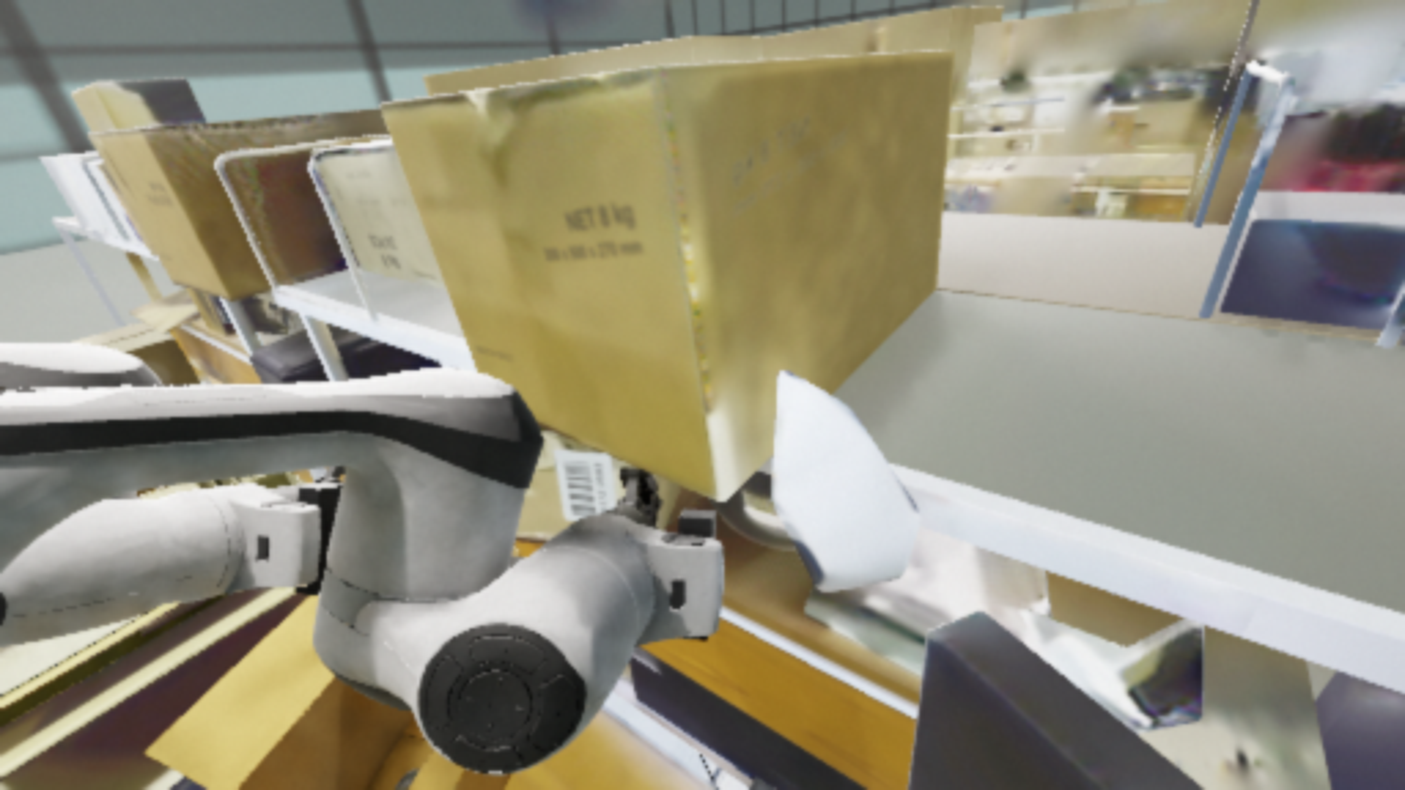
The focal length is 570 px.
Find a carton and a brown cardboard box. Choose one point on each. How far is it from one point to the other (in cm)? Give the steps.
Carton: pixel (174, 198), depth ≈ 90.7 cm
Brown cardboard box: pixel (709, 250), depth ≈ 33.4 cm
Gap across the image ≈ 87.8 cm
Depth gap = 90.7 - 33.4 = 57.3 cm
Total distance = sqrt(gap across the image^2 + depth gap^2) = sqrt(87.8^2 + 57.3^2) = 104.8 cm
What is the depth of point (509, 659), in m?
0.25
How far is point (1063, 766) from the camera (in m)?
0.24
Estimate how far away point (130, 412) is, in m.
0.21
